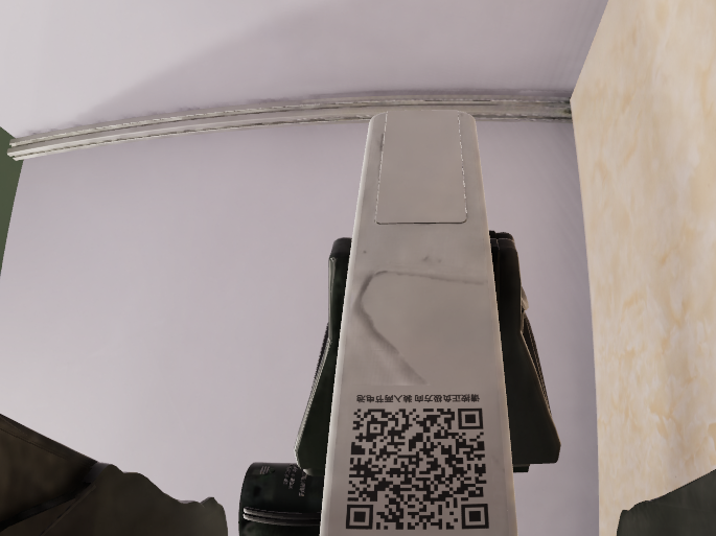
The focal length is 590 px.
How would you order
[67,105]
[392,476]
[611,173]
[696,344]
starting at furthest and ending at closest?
1. [67,105]
2. [611,173]
3. [696,344]
4. [392,476]

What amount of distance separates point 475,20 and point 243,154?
0.401m

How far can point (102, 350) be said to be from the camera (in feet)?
2.729

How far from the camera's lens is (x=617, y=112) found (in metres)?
0.565

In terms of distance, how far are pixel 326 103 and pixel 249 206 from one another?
187 millimetres

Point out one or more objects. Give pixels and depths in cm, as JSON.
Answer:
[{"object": "white remote control", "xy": [408, 304], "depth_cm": 13.3}, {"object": "white battery cover", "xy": [407, 180], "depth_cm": 16.7}]

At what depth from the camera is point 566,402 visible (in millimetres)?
713

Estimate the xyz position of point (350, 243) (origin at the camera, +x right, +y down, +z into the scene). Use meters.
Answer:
(-0.002, -0.006, 0.158)

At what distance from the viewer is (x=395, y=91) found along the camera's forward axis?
0.850m

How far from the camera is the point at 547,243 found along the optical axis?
785 millimetres

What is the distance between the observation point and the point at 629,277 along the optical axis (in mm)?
540

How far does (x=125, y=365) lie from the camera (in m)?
0.820

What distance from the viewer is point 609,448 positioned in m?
0.590

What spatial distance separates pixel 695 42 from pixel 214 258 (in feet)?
2.223

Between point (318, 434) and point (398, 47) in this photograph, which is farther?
point (398, 47)

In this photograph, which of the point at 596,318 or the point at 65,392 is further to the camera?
the point at 65,392

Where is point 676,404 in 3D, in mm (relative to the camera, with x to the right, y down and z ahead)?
(253, 106, 414)

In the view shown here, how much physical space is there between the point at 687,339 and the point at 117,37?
74.0cm
